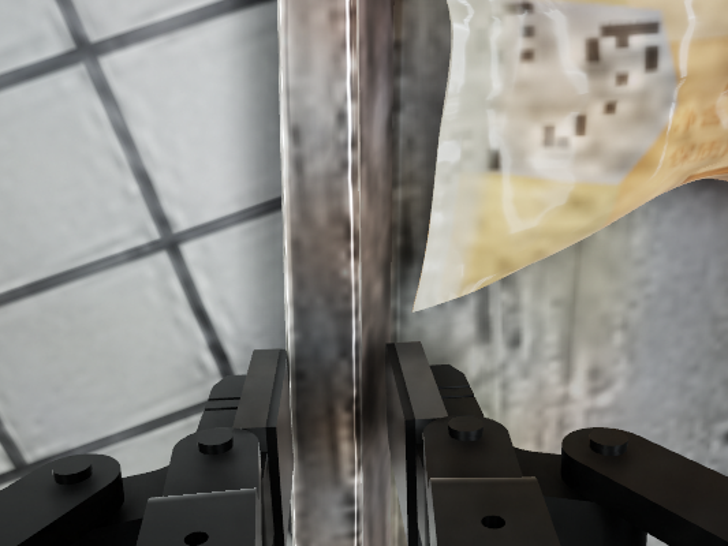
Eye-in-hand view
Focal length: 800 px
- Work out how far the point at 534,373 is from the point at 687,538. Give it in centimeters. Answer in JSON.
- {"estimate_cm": 8.0}
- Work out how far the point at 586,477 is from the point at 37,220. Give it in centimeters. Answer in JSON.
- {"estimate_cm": 10.9}
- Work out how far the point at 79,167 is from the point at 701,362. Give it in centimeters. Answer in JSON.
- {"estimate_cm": 13.7}
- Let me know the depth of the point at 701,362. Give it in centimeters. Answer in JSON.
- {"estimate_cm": 17.9}
